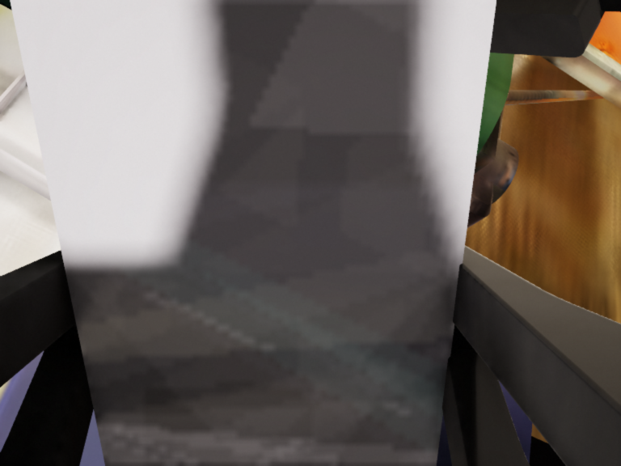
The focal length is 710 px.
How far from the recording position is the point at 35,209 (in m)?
0.38

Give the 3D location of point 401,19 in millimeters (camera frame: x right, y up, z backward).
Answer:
(10, 24, -81)

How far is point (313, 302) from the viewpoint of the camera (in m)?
0.10

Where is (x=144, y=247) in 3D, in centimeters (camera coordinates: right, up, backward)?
(-2.2, -0.2, -9.5)

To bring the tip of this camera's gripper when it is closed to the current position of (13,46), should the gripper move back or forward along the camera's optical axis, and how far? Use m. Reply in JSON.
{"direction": "forward", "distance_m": 0.290}

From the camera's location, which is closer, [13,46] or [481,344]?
[481,344]

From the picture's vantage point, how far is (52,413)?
100 mm

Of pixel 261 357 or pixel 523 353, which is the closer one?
pixel 523 353

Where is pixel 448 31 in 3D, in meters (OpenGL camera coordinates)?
(0.016, 0.023, -0.081)

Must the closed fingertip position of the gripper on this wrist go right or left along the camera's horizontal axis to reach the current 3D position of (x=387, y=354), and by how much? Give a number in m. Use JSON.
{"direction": "right", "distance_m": 0.018}

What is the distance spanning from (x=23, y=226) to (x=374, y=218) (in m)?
0.32

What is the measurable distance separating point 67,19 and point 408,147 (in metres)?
0.04

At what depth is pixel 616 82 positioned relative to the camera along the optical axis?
56.2 cm

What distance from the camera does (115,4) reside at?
0.260 feet

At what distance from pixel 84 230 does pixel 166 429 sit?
0.04 meters

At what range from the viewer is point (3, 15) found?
0.41 m

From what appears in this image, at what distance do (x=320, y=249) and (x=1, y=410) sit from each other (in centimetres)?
28.9

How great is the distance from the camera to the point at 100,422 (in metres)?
0.11

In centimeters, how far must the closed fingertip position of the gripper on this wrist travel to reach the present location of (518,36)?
17.8

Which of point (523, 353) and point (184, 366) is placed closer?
point (523, 353)

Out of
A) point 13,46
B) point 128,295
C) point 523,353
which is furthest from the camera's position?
point 13,46

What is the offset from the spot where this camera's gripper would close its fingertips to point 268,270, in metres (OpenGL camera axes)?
(0.001, 0.001, 0.021)

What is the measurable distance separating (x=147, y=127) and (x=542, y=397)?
0.05 m

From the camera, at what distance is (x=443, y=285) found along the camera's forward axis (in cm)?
9.9

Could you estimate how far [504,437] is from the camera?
3.86 inches

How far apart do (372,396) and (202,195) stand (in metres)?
0.04

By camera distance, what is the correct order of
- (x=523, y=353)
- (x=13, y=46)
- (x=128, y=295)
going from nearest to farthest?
(x=523, y=353)
(x=128, y=295)
(x=13, y=46)
